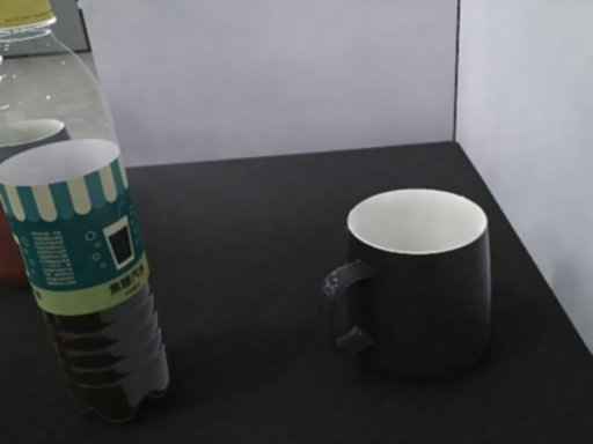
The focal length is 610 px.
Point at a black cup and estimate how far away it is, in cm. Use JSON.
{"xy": [419, 278], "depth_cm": 33.3}
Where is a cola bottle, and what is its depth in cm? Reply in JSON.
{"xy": [50, 176], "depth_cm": 27.9}
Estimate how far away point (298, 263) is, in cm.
50.1
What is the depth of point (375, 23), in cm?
67.0
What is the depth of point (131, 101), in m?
0.73
